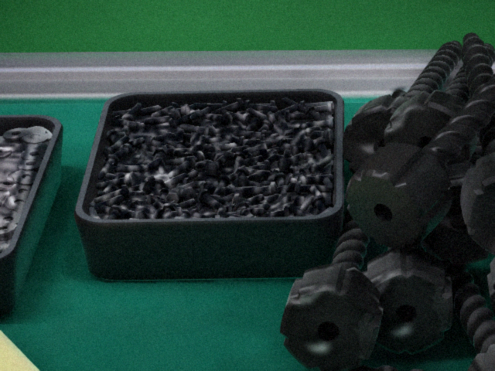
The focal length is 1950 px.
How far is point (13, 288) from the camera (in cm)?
55.4
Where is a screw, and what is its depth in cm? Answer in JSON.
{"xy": [213, 203], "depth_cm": 57.5}
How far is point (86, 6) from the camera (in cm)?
78.7
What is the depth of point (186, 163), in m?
0.607
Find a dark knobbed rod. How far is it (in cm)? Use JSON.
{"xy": [319, 311], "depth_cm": 50.2}
